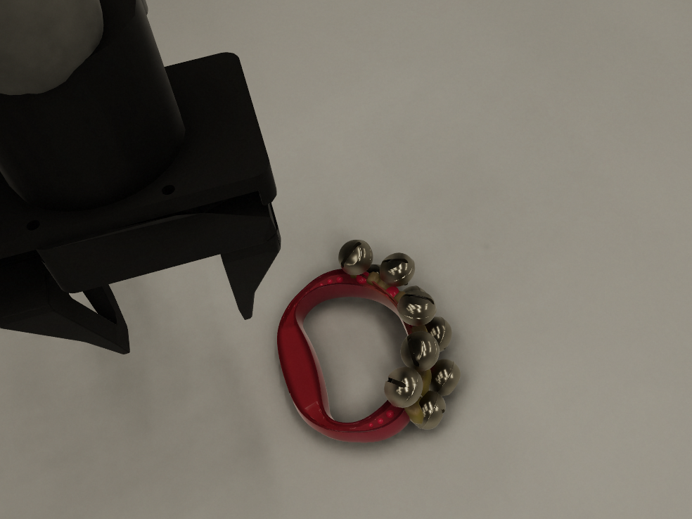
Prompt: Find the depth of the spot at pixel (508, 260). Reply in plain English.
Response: Estimated at 425 millimeters.

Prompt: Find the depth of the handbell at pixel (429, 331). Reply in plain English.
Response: Estimated at 379 millimeters.

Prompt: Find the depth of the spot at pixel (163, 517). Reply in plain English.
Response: Estimated at 347 millimeters.

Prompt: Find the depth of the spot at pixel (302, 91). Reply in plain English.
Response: Estimated at 545 millimeters.

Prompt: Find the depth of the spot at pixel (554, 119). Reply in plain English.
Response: Estimated at 498 millimeters.

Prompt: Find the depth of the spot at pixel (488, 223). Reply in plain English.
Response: Estimated at 445 millimeters.

